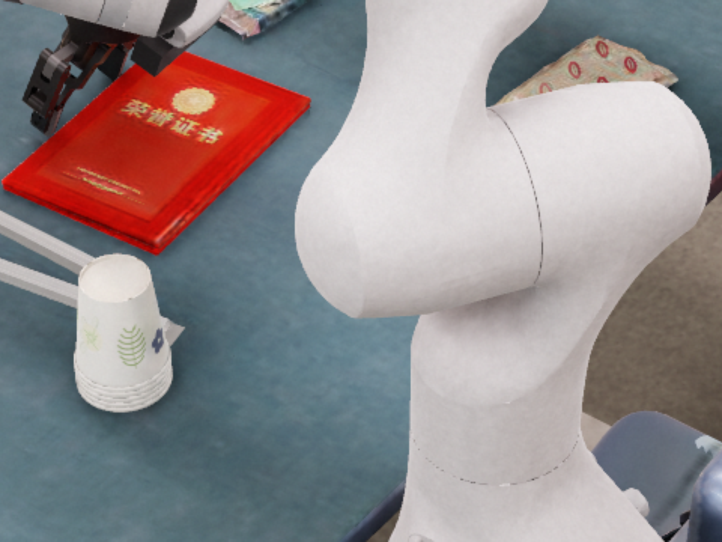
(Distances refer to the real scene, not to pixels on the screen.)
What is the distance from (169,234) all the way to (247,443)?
230 mm

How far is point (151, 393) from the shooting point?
6.000 ft

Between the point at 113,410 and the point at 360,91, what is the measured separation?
18.58 inches

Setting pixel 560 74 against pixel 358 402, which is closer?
pixel 358 402

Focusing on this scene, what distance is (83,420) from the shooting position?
5.988 feet

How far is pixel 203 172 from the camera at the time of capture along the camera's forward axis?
201.7 centimetres

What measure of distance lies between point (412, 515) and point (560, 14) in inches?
27.85

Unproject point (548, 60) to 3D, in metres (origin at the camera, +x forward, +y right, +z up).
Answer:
(2.142, 0.162, 0.182)

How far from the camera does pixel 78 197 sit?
1.99 metres

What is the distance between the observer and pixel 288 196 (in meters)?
2.01

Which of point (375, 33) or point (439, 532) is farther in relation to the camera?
point (439, 532)

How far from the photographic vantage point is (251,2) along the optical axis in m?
2.18

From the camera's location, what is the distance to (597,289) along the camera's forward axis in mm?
1477

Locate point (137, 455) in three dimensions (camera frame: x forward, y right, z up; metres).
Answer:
(1.799, -0.163, -0.134)

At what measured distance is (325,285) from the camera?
1433 millimetres

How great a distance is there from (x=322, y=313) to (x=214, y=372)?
103mm

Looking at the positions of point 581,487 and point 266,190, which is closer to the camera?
point 581,487
